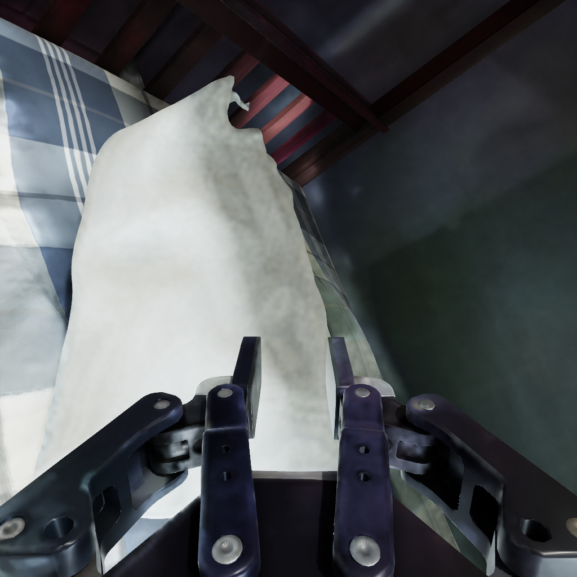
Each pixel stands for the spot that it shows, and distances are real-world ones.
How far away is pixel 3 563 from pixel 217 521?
0.140ft

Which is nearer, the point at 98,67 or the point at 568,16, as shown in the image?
the point at 98,67

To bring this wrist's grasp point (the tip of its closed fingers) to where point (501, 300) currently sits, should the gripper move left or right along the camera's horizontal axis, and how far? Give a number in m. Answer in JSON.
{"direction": "right", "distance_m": 0.491}

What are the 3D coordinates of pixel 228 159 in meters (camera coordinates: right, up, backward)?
(-0.078, 0.168, -0.590)

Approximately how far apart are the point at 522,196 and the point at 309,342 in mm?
752

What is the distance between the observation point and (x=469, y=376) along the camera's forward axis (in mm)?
1081

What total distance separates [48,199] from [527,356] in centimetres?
98.2

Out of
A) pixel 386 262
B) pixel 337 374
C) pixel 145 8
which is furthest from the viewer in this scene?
pixel 386 262

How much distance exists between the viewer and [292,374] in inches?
19.30

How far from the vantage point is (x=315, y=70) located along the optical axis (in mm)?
884

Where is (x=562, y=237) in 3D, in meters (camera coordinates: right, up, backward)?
(0.597, 0.111, -0.987)

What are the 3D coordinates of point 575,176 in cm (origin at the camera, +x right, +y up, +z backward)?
(61.9, 24.3, -97.9)

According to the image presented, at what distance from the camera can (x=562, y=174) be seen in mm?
992

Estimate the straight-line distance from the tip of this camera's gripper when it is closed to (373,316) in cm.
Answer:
106.4

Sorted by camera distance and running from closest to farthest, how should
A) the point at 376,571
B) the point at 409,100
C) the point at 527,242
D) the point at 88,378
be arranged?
the point at 376,571 → the point at 88,378 → the point at 527,242 → the point at 409,100

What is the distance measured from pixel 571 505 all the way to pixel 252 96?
95.1 cm

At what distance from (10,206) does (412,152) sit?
977 millimetres

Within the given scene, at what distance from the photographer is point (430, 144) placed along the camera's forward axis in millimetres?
1160

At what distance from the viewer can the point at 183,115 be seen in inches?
20.68

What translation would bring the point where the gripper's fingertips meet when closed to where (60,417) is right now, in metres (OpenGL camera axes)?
(-0.156, -0.059, -0.121)

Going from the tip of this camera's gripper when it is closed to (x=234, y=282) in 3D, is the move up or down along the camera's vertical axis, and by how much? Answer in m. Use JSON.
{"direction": "up", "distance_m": 0.035}

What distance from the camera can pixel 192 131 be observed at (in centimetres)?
53.6

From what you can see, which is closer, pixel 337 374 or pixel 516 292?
pixel 337 374

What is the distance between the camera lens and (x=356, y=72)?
1.288 meters

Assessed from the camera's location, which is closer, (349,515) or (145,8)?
(349,515)

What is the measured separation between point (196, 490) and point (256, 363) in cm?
26.3

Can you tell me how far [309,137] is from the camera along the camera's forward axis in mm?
1120
